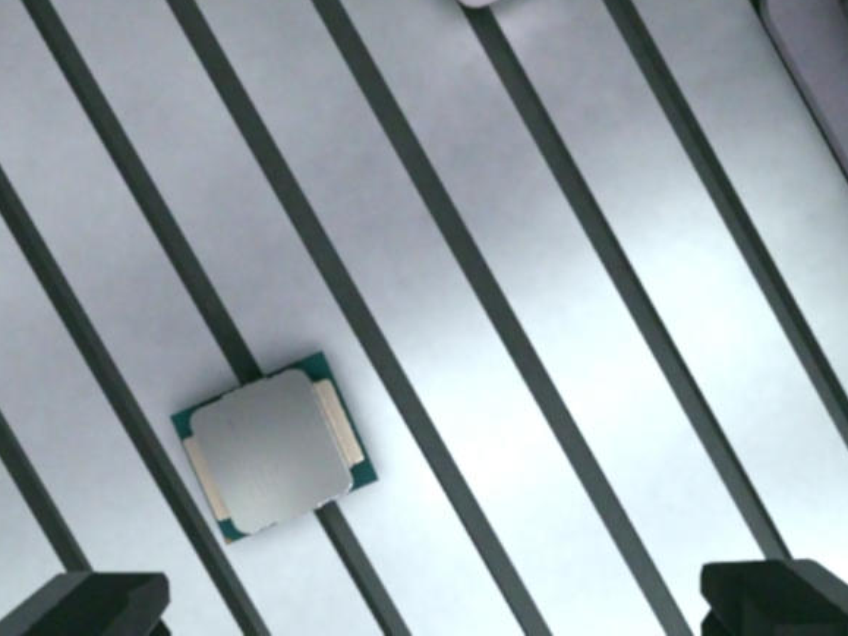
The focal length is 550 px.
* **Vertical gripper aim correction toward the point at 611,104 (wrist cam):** up
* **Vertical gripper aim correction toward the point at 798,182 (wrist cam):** up
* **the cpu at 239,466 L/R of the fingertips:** left
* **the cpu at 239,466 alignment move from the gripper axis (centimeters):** 6.0 left, then 1.0 down
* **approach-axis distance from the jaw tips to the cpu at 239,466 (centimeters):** 8.9
